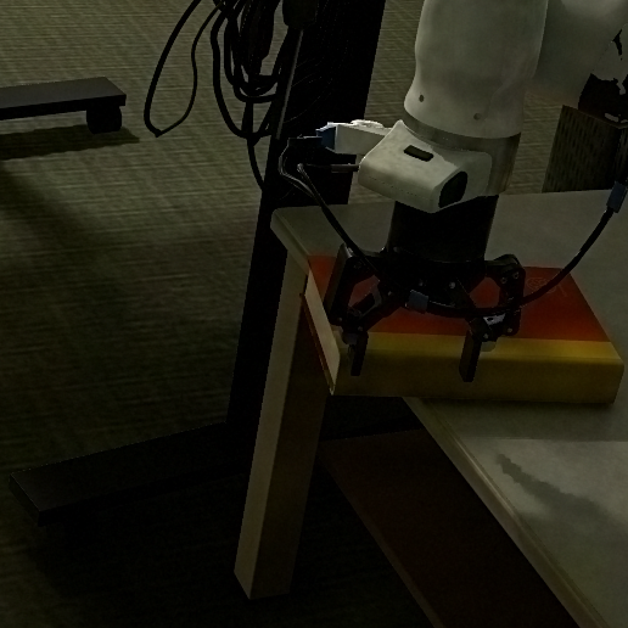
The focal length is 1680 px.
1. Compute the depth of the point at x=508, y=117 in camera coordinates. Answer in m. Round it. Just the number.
1.2
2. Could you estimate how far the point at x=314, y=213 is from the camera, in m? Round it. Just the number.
1.6
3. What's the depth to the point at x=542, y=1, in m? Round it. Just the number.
1.2
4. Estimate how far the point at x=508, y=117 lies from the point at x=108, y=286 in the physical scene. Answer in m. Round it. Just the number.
1.2
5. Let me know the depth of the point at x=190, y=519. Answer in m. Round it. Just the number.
1.9
